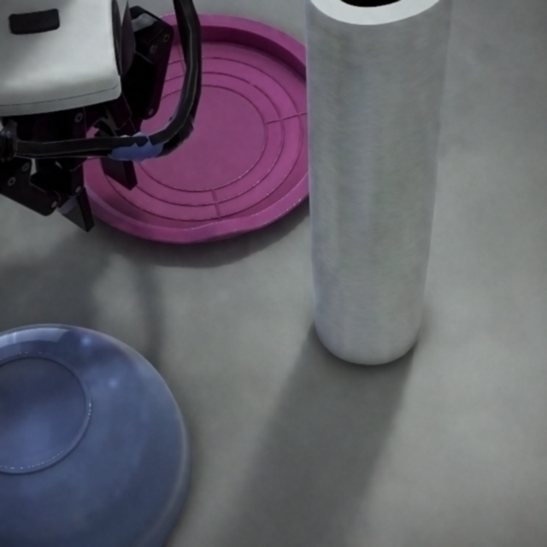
Question: Give me the range from the camera to the white paper roll at 362,148.
Answer: Approx. 54.8 cm.

Question: Would you say the point at 478,199 sits under 43 cm away from the camera? Write 1 for yes and 0 for no.
Answer: 0

Question: Find the distance between the point at 105,281 and the camera.
Answer: Approx. 75.8 cm.

Question: In this picture, how far from the camera is the point at 280,282?
Answer: Approx. 75.1 cm.

Question: What's the range from the camera to the point at 420,205?
Answer: Approx. 59.9 cm.

